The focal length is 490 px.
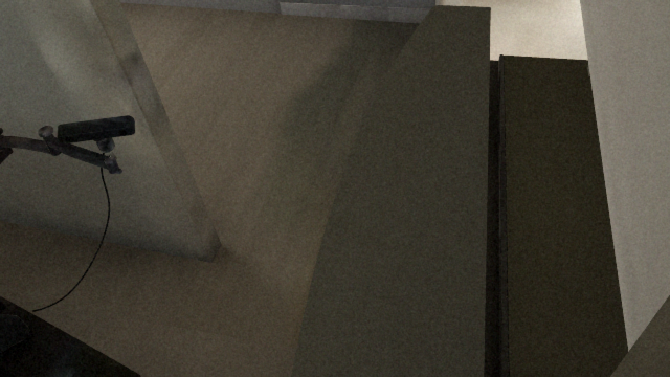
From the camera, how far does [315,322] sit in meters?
0.255

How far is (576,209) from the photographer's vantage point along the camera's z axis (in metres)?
0.354

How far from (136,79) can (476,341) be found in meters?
1.739

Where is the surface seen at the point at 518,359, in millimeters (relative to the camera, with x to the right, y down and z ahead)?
(106, 99, 280)

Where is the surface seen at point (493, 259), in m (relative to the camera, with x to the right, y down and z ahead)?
(0.110, 0.049, 0.337)

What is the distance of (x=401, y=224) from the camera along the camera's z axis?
0.297 metres

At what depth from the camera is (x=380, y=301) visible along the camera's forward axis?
26.2 centimetres

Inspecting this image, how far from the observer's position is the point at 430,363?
23.6 centimetres

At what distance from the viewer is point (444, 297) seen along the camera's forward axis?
10.25 inches

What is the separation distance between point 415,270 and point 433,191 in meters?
0.064

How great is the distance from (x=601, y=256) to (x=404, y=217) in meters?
0.140

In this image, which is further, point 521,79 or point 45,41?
point 45,41

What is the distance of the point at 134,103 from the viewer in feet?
5.757

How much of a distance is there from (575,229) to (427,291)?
0.144 m

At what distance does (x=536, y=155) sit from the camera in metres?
0.396

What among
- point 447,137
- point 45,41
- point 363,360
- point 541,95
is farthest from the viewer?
point 45,41

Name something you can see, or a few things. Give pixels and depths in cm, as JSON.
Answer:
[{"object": "dark grey refrigerator", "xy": [434, 293], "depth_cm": 26.2}]

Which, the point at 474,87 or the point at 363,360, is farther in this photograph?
the point at 474,87
